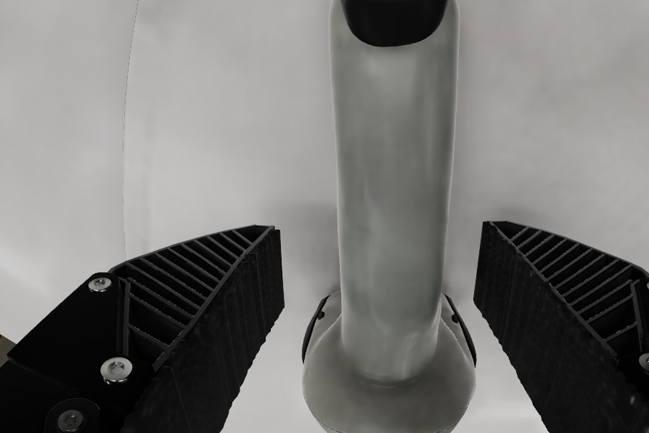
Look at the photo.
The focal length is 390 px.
### how much to move the arm left or right and up or down so it lines up with the spot at <543, 40>
Use cm. A rough figure will do.
Right 6 centimetres / up 7 centimetres

### How far forward along the gripper's pointing direction does the spot at <543, 40> sit relative to the gripper's fingertips? Use cm. A rough figure will do.
~2 centimetres

